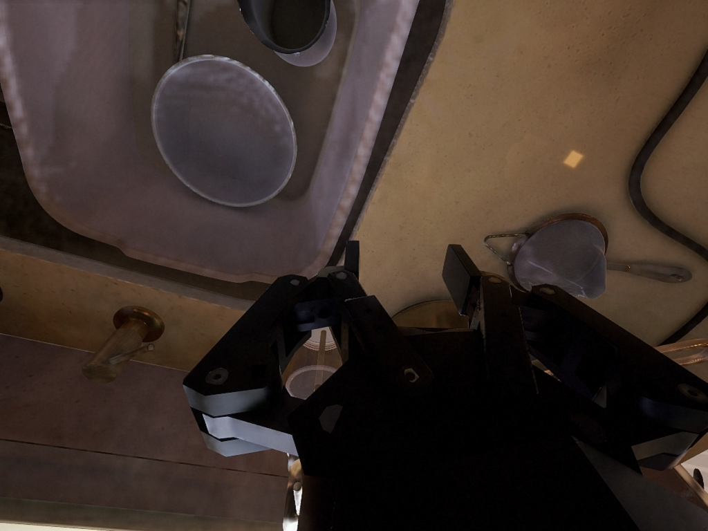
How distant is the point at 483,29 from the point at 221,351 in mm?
270

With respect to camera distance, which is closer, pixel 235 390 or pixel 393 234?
pixel 235 390

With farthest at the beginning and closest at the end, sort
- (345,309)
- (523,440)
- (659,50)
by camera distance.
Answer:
(659,50) → (345,309) → (523,440)

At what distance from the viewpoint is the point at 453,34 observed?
0.700ft

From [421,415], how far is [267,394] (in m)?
0.04

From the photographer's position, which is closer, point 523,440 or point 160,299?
point 523,440

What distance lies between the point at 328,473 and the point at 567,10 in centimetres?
31.3

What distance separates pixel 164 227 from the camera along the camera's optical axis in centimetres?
35.3

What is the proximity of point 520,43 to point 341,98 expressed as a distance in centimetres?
21.5

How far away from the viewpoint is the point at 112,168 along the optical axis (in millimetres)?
364

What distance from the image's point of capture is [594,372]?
0.339 ft

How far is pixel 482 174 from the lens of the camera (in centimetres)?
26.8

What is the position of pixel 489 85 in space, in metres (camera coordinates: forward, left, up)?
(0.231, -0.108, 0.143)

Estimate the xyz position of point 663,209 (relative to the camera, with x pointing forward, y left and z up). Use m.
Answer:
(0.295, -0.313, 0.057)

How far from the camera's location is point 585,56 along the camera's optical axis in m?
0.22

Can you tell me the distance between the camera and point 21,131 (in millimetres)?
261

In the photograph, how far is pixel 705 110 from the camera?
9.78 inches
